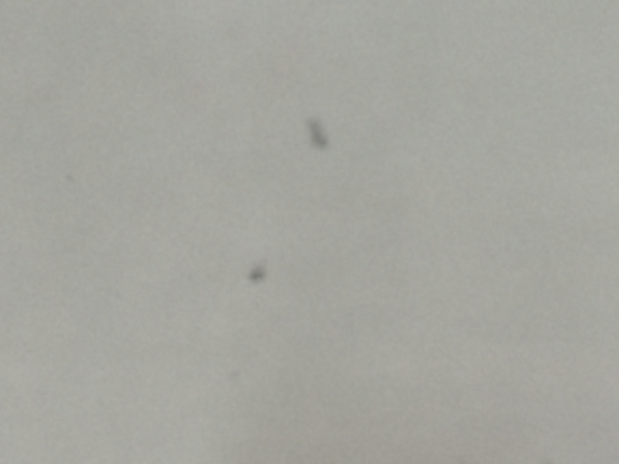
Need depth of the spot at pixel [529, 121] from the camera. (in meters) It's about 0.107 m away.
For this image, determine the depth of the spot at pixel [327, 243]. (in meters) Maybe 0.108 m.
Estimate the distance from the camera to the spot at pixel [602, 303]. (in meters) Around 0.108 m.
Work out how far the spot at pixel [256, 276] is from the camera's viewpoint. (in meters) Its depth is about 0.108 m.
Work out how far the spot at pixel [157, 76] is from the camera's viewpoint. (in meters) Maybe 0.108 m.
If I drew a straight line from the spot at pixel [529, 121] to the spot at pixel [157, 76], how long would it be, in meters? Approximately 0.030 m.
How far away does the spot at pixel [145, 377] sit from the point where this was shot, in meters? 0.109 m from the camera.
